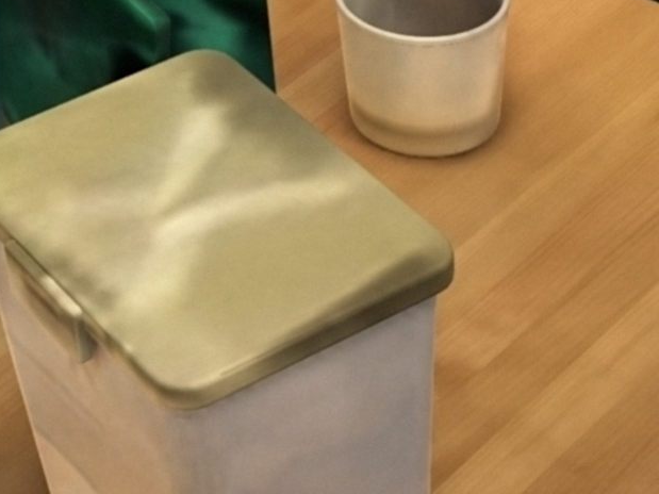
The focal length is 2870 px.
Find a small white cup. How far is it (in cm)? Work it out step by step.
Pixel: (414, 3)
Edge pixels: (343, 51), (504, 51)
Size in pixels = 504 - 343 = 161 px
Real size ~ 7.0 cm
Distance from the camera = focal length * real size / size in pixels = 2870 * 7.0 / 161 = 124.8 cm
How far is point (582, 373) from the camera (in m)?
1.133
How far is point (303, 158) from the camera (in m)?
0.999
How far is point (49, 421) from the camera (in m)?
1.034
